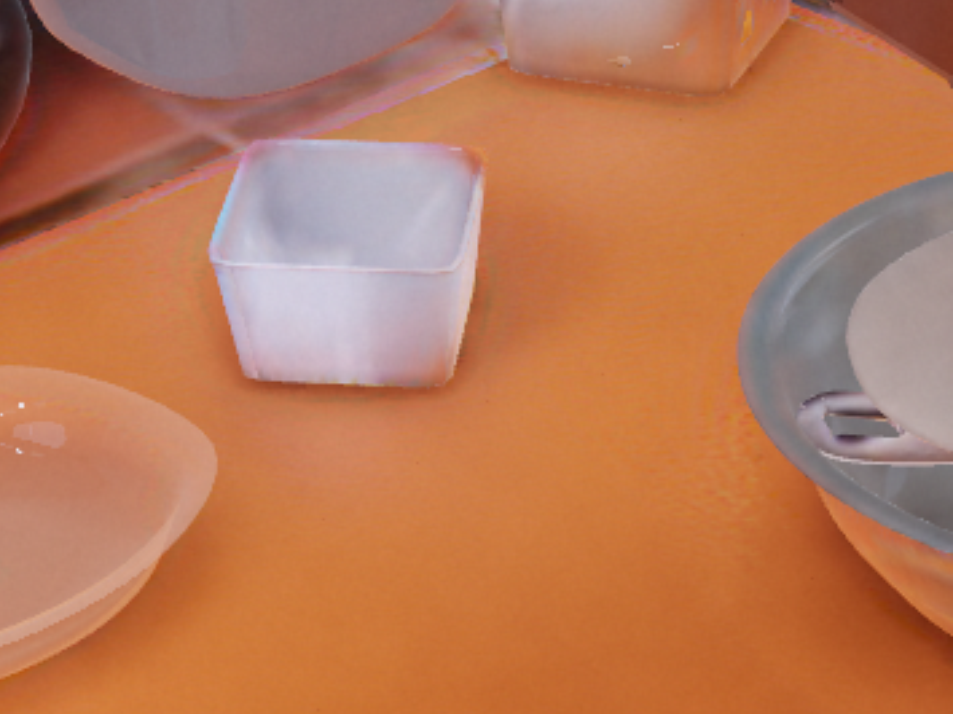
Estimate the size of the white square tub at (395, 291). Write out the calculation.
Actual size ≈ 8.6 cm
Edges: (209, 255), (474, 267)
Size in pixels = sqrt((474 - 209)^2 + (267 - 255)^2) = 265 px
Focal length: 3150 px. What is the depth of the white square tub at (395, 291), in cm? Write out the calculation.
Depth = focal length * actual size / size in pixels = 3150 * 8.6 / 265 = 102.2 cm
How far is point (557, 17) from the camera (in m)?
1.188
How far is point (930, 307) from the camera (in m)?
0.719
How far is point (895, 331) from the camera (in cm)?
71.4
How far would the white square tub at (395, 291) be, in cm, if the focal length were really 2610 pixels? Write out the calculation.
Depth = focal length * actual size / size in pixels = 2610 * 8.6 / 265 = 84.7 cm
